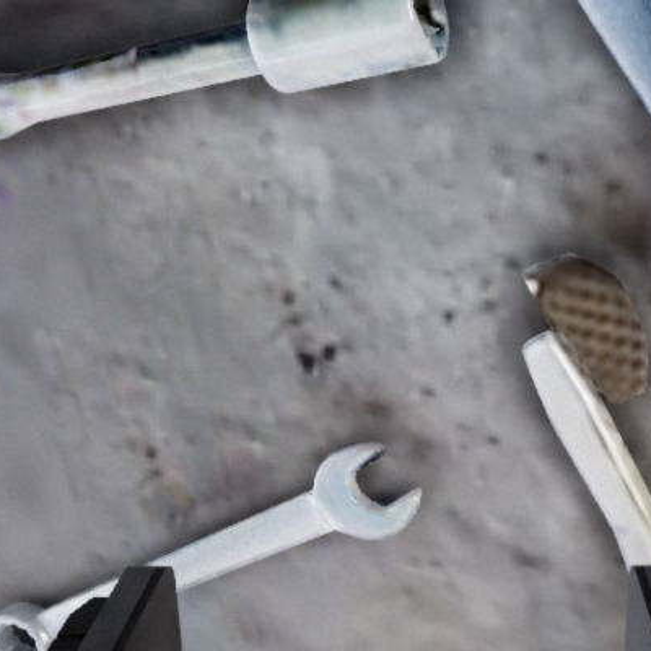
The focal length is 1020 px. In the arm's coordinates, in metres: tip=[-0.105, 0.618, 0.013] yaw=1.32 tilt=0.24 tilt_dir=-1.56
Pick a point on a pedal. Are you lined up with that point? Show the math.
Pedal: pixel (598, 329)
Spot straight below the gripper: (495, 406)
Offset right in the image: about 0.025 m
Offset up in the image: about 0.025 m
Image right, in the arm's axes = (cos(yaw), sin(yaw)) = (cos(1.32), sin(1.32)) = (0.248, 0.969)
Image up, in the arm's axes = (-sin(yaw), cos(yaw)) = (-0.969, 0.248)
Move = offset right * image right + offset up * image up = 0.025 * (0.248, 0.969) + 0.025 * (-0.969, 0.248) = (-0.018, 0.030) m
New position = tip + move = (-0.105, 0.618) + (-0.018, 0.030) = (-0.123, 0.648) m
Length of the move = sqrt((-0.018)^2 + 0.030^2) = 0.035 m
Lined up (within 0.02 m)? 0.035 >= 0.02, so no
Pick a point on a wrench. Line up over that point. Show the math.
Wrench: pixel (337, 505)
Spot straight below the gripper: (495, 406)
Offset right in the image: about -0.040 m
Offset up in the image: about -0.030 m
Image right, in the arm's axes = (cos(yaw), sin(yaw)) = (cos(1.32), sin(1.32)) = (0.248, 0.969)
Image up, in the arm's axes = (-sin(yaw), cos(yaw)) = (-0.969, 0.248)
Move = offset right * image right + offset up * image up = -0.040 * (0.248, 0.969) + (-0.030) * (-0.969, 0.248) = (0.019, -0.046) m
New position = tip + move = (-0.105, 0.618) + (0.019, -0.046) = (-0.086, 0.572) m
Length of the move = sqrt(0.019^2 + (-0.046)^2) = 0.050 m
Lined up to begin with (within 0.02 m)? 0.050 >= 0.02, so no
